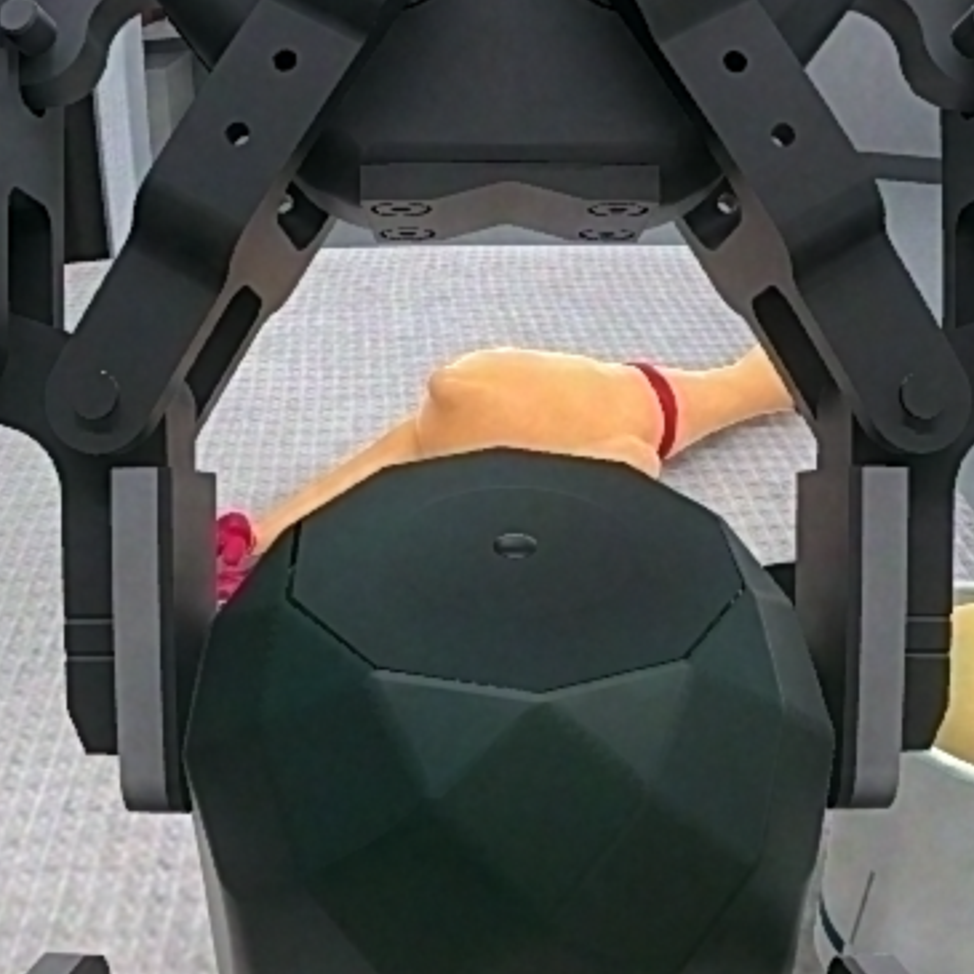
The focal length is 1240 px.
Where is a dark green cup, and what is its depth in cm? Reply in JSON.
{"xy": [492, 879], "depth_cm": 10.6}
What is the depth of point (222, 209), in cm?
11.5
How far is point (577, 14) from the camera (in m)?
0.12
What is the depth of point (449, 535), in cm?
12.6
